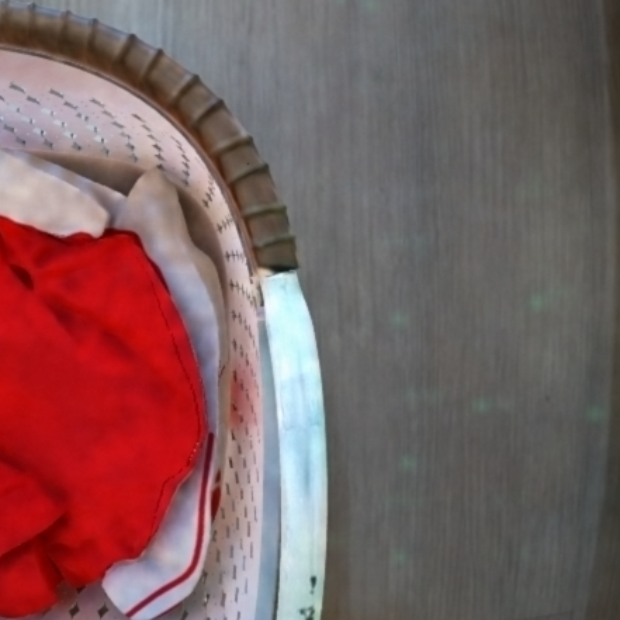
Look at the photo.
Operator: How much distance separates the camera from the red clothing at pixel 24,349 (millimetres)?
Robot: 244 mm
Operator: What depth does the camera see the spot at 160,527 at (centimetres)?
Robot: 26.2 cm
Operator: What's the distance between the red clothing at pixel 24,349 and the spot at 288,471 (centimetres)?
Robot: 14.2 cm
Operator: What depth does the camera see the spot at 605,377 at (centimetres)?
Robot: 31.9 cm
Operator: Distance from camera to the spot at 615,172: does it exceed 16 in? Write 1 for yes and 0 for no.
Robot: 0
